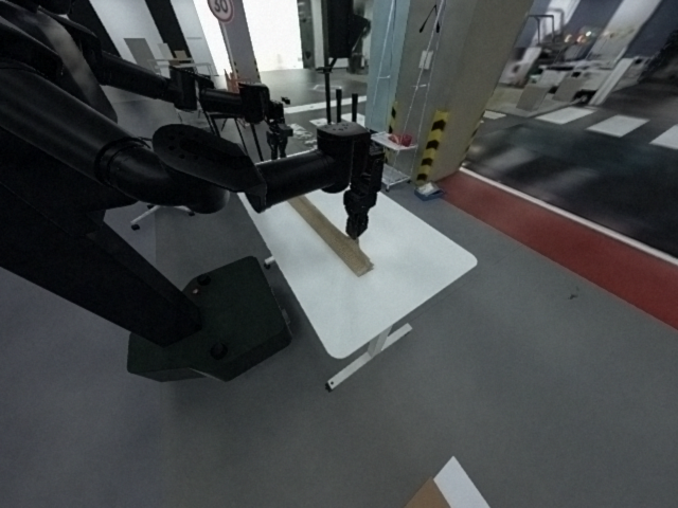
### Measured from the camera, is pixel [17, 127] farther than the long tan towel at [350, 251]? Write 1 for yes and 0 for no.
0

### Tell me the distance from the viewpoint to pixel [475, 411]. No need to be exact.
I'd say 105 centimetres.

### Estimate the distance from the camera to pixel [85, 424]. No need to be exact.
Depth: 102 centimetres.

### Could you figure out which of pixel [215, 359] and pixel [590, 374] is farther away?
Pixel [590, 374] lies farther out.

